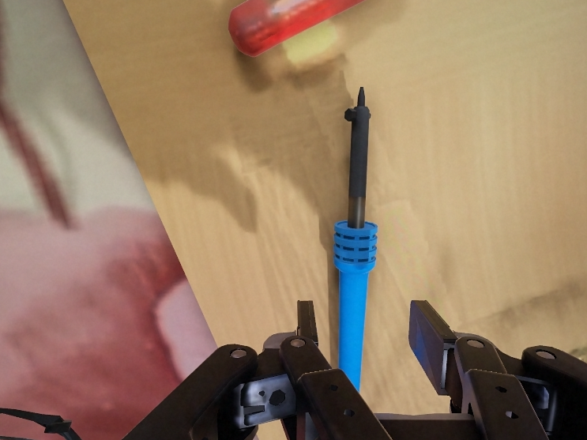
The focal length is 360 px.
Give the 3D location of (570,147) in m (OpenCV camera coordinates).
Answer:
(0.158, -0.041, 0.206)

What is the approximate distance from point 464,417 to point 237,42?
18.2cm

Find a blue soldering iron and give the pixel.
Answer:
(347,248)

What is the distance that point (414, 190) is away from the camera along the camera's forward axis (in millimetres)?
211

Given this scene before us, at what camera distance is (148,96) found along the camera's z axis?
0.668ft

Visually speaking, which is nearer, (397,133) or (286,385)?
(286,385)

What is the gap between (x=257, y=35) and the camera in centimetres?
18.0

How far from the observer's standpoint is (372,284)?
221 millimetres

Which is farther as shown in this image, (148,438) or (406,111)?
(406,111)

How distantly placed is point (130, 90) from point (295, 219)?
0.118 m

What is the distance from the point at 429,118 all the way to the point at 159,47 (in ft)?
0.507

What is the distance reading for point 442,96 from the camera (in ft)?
0.662

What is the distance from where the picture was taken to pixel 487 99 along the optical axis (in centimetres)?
20.2

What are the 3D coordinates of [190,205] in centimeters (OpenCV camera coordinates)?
(-6.0, -0.8, 21.4)

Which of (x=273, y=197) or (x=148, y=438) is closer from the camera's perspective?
(x=148, y=438)

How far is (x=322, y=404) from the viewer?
3.22 inches

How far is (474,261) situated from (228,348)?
0.546 ft

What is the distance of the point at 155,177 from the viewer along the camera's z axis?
0.693ft
